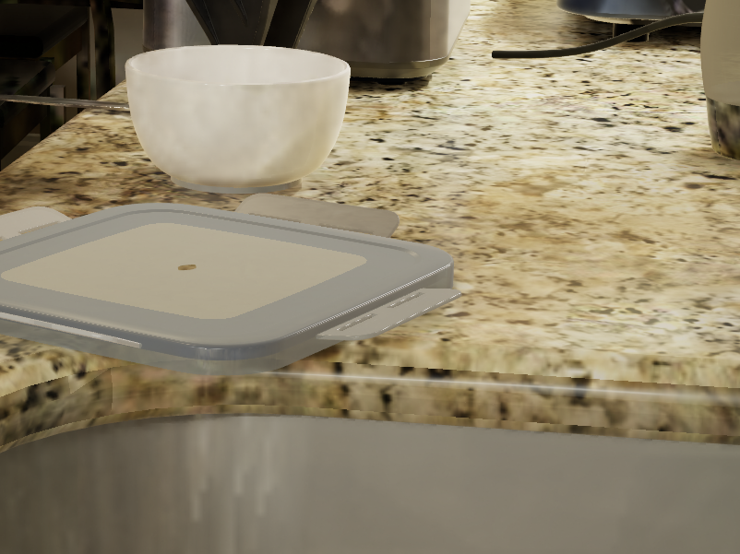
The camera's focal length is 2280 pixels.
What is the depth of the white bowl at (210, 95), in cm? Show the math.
Actual span: about 10.0 cm
Edge pixels: (132, 119), (343, 119)
Span in the image = 343 - 132 = 211 px
Depth = focal length * actual span / span in the image = 2280 * 10.0 / 211 = 108.1 cm
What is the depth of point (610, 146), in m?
1.194
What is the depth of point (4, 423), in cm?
79.8
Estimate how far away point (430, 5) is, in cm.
133.0
